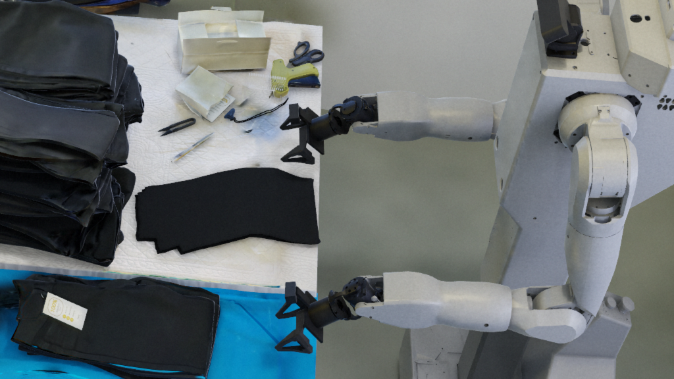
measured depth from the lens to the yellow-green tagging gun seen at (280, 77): 3.73m
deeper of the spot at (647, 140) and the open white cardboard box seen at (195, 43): the open white cardboard box seen at (195, 43)
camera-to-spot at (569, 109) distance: 2.85m
